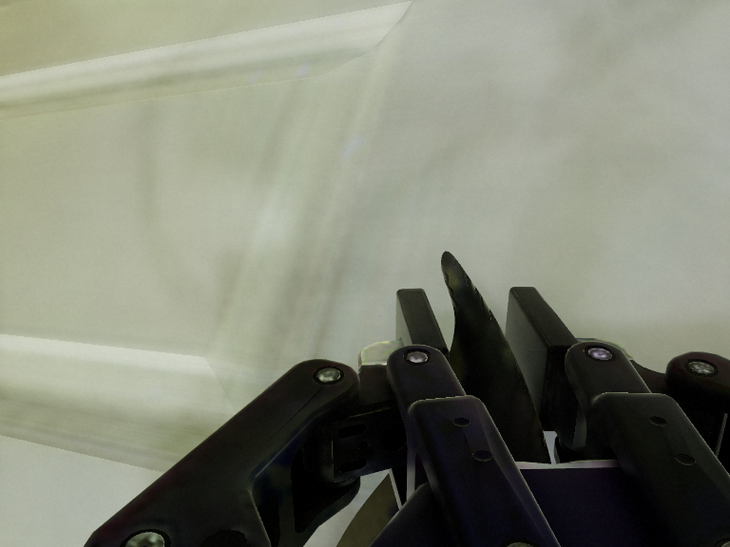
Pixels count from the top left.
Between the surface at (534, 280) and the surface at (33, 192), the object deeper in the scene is the surface at (33, 192).
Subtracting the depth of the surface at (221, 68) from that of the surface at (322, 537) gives -17.7cm.
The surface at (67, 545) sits 24.1cm from the camera.
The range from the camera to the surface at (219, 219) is 30.0cm.
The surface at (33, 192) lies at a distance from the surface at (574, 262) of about 32.0cm.
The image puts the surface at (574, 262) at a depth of 21.7cm.
